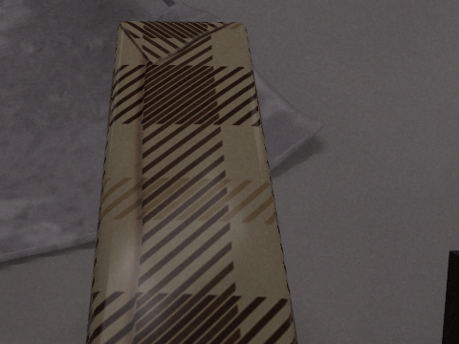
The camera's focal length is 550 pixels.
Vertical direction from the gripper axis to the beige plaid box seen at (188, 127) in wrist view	up
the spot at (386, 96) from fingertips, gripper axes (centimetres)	10.2 to the right, then 3.5 up, then 17.0 forward
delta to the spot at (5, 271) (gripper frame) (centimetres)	6.3 to the left, then 2.8 down, then 10.0 forward
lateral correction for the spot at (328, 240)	right
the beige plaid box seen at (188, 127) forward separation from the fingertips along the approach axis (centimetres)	1.0
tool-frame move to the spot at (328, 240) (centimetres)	5.9 to the right, then 1.9 down, then 11.0 forward
